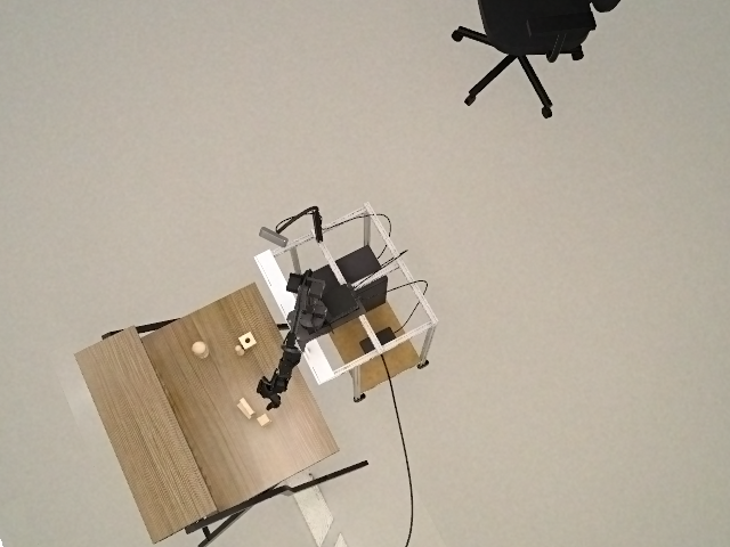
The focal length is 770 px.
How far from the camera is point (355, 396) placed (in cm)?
305.6

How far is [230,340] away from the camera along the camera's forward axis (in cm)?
254.7

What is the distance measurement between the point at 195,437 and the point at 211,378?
0.624 feet

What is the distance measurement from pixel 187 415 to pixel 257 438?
0.776 ft

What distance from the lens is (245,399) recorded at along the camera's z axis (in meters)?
2.481

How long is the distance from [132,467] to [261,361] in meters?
0.512

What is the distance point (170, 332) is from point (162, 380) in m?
0.161

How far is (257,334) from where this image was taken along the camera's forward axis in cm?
255.4

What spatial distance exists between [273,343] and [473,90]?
5.633 feet

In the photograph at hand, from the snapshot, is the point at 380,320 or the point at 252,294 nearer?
the point at 252,294

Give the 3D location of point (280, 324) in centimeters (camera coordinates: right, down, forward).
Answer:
(-35.5, 21.2, 322.0)

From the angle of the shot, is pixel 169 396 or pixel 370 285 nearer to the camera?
pixel 169 396

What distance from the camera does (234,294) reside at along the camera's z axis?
2600mm

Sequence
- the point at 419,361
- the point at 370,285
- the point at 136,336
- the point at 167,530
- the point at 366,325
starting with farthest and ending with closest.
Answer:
1. the point at 419,361
2. the point at 370,285
3. the point at 366,325
4. the point at 136,336
5. the point at 167,530

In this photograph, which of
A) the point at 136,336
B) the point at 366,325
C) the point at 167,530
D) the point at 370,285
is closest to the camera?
the point at 167,530

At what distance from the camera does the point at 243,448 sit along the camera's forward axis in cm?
242.9

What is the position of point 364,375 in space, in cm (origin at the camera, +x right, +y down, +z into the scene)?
(-0.2, 40.5, 306.4)

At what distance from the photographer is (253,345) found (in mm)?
2541

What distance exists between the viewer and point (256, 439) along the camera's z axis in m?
2.438

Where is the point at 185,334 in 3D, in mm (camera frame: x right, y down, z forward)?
(-594, 202, 2553)

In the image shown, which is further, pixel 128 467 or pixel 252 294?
pixel 252 294

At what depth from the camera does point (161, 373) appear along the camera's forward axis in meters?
2.509

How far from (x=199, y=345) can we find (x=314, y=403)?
41.2 cm
